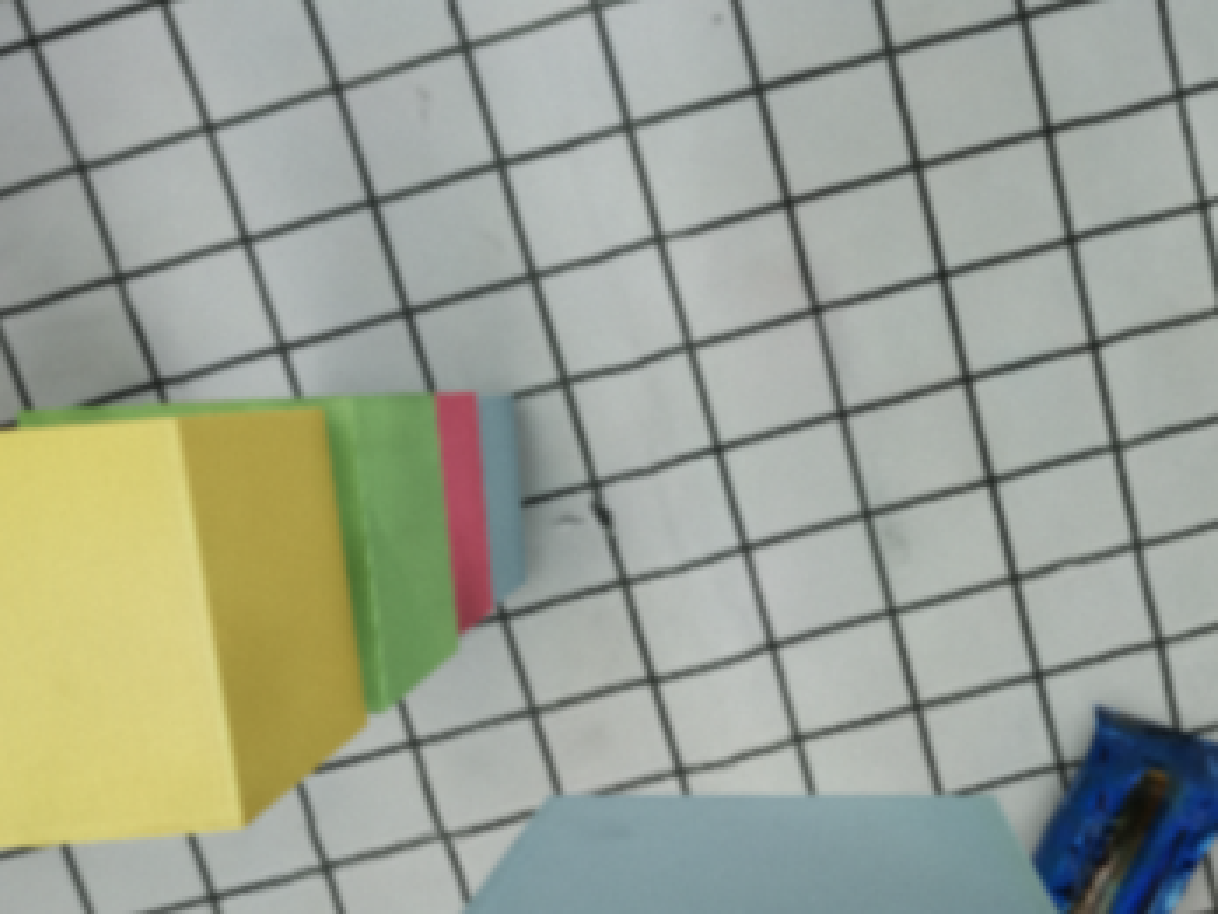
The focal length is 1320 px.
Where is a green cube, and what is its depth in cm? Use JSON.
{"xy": [390, 579], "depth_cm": 30.2}
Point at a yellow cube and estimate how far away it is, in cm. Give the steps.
Location: (5, 597)
Edges: (46, 427), (76, 843)
Apparent size = √((76 − 46)² + (843 − 427)²) = 417 px
Real size ≈ 7.0 cm
Depth = focal length × real size / apparent size = 1320 × 7.0 / 417 = 22.2 cm
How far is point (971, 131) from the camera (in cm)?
47.0
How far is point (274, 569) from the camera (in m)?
0.248
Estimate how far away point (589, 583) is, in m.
0.499
